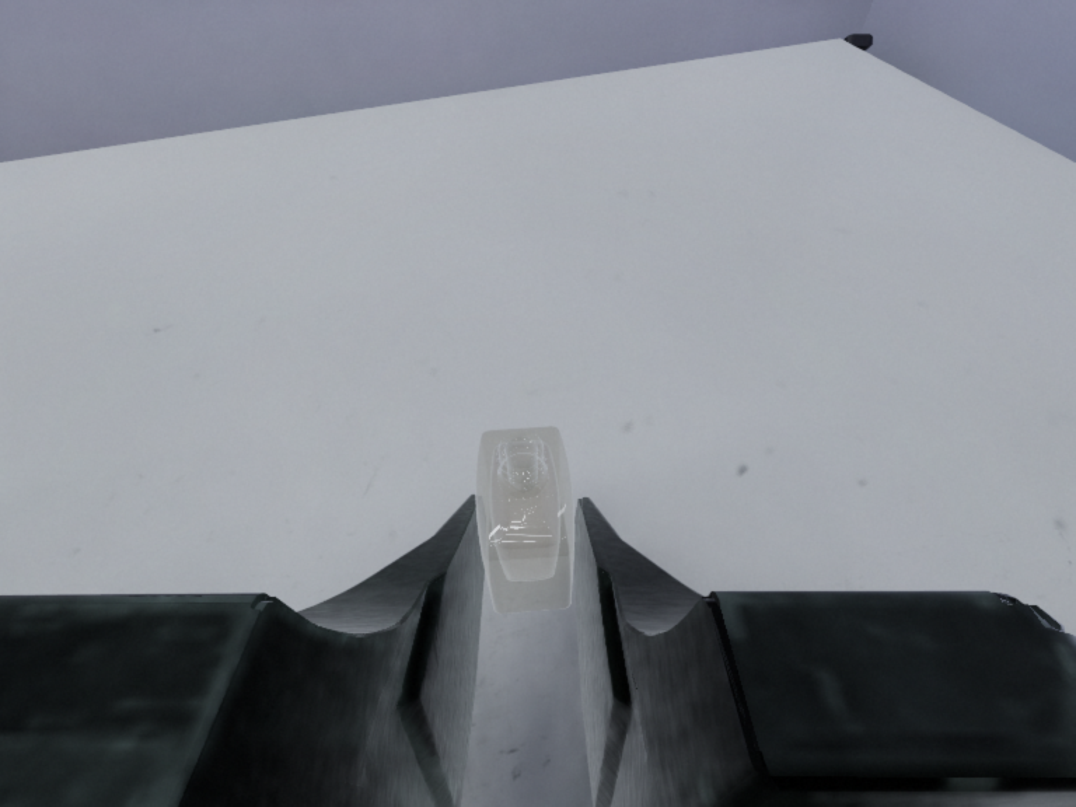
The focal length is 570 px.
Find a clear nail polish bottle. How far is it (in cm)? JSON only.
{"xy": [527, 470], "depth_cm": 11.2}
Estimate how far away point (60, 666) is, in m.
0.033
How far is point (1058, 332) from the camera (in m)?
0.262
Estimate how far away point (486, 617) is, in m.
0.182
